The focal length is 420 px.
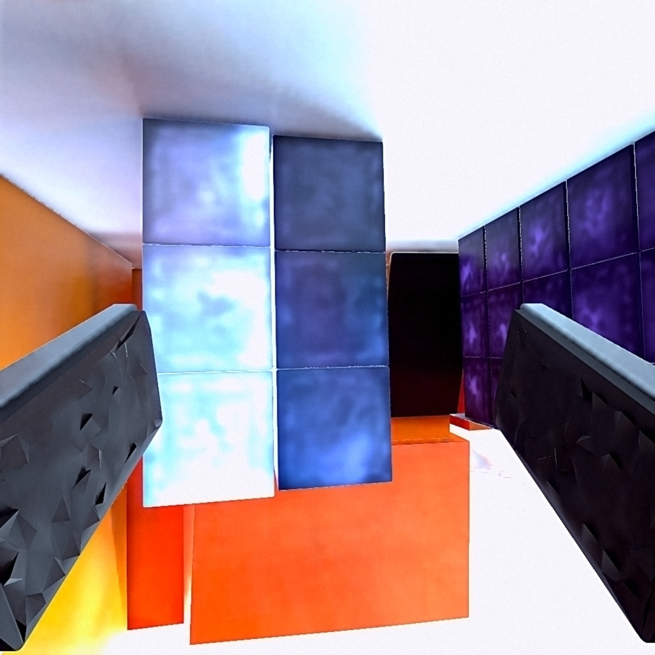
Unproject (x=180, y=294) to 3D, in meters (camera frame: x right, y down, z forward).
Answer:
(-0.050, -0.011, 0.144)

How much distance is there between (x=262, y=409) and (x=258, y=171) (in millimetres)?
84

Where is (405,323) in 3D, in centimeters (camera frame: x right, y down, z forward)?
(6.9, -0.4, 37.4)

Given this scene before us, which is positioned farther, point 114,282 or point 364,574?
point 364,574

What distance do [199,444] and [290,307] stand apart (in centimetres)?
5.7

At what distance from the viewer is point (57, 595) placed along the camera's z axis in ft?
0.772

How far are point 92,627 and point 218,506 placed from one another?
121mm

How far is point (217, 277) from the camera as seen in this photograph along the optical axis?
0.481 ft

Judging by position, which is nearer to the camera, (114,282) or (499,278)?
(499,278)

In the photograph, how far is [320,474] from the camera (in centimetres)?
15.6

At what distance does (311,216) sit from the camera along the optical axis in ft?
0.523

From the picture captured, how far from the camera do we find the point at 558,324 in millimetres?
67

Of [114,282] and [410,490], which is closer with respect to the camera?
[114,282]

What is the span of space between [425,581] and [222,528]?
201 mm

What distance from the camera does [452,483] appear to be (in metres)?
0.414

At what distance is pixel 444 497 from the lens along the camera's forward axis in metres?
0.412

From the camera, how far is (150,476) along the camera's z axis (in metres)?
0.140
